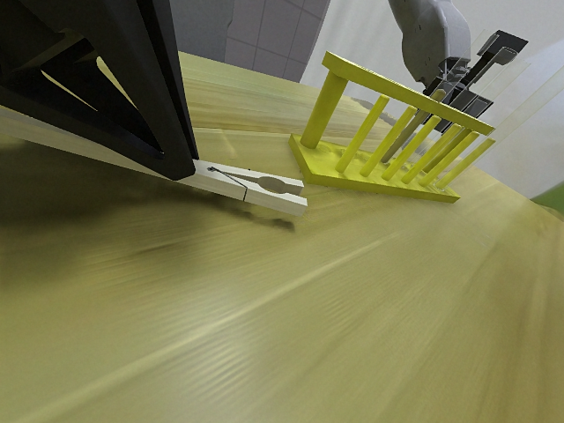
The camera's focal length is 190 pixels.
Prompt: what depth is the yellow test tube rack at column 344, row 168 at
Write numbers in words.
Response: One hundred eighty-eight millimetres.

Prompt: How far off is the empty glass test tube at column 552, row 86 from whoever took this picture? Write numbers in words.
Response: One hundred seventy millimetres.

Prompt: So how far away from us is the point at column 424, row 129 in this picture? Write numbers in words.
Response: One hundred seventy-nine millimetres.

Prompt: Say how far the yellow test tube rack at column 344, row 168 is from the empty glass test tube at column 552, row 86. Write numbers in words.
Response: One hundred ninety-two millimetres.

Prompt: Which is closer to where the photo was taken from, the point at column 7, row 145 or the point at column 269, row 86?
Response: The point at column 7, row 145.

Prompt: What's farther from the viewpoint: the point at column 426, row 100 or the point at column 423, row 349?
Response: The point at column 426, row 100.

